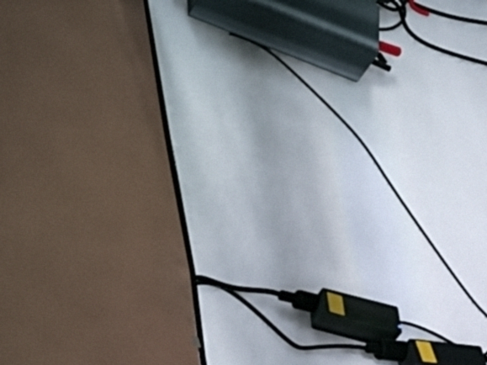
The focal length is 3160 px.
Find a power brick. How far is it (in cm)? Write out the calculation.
Pixel: (374, 323)
Edge pixels: (351, 339), (362, 297)
Apparent size = sqrt((362 - 351)**2 + (339 - 297)**2) = 43 px
Actual size ~ 4.8 cm
Distance = focal length * actual size / apparent size = 3160 * 4.8 / 43 = 352.7 cm
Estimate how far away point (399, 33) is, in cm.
386.4
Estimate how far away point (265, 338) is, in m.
3.38
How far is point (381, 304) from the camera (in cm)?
346.9
